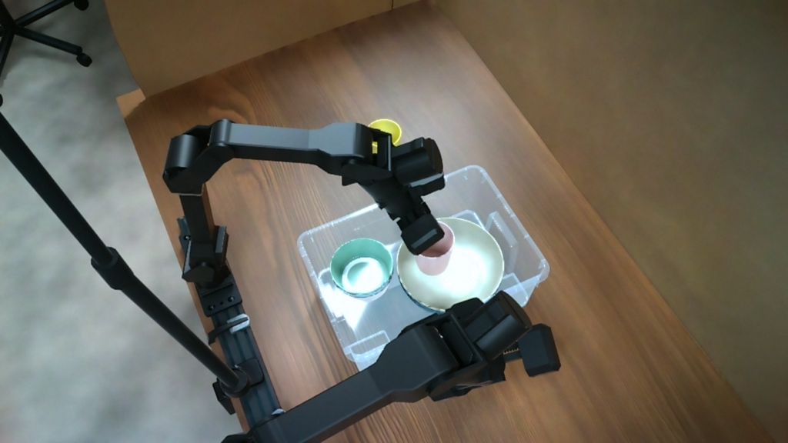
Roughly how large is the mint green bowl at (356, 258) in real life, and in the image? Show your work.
Actual span ≈ 11.9 cm
Edge pixels: (330, 266), (393, 266)
Span in pixels = 393 - 330 = 63 px
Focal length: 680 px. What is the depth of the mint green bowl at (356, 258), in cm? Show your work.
Distance from the camera = focal length · actual span / span in pixels = 680 · 11.9 / 63 = 128.4 cm
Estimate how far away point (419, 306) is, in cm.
125.0
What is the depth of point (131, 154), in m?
2.51
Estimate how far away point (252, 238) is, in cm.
140.9
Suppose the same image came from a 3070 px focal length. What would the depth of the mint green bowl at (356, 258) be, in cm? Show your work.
Distance from the camera = focal length · actual span / span in pixels = 3070 · 11.9 / 63 = 579.9 cm
